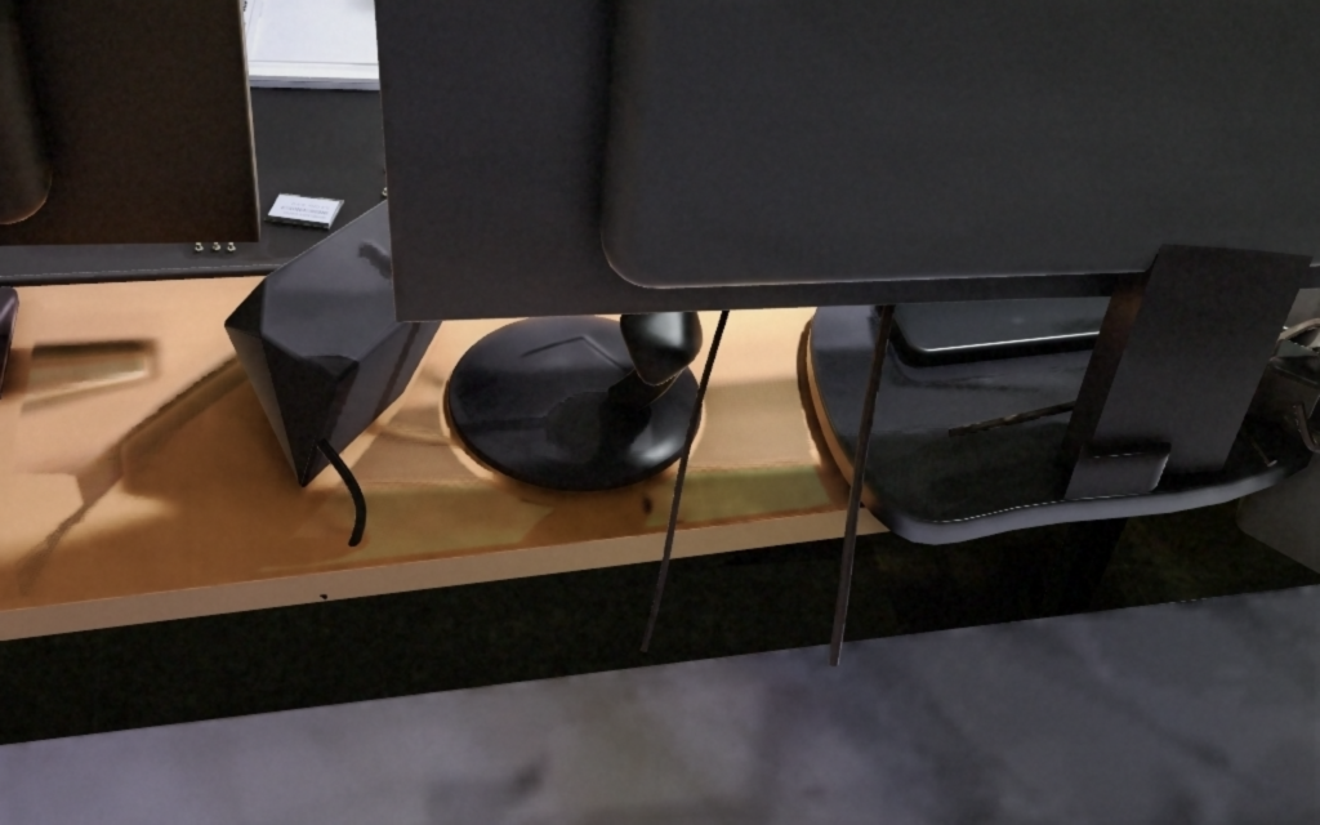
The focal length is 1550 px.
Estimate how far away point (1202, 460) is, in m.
0.616
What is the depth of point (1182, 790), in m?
0.578
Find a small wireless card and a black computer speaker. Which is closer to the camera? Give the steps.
Small wireless card: pixel (313, 206), depth ≈ 72.8 cm
Black computer speaker: pixel (326, 359), depth ≈ 57.0 cm
Comparison: 57.0 < 72.8
Closer: black computer speaker
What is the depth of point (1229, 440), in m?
0.610
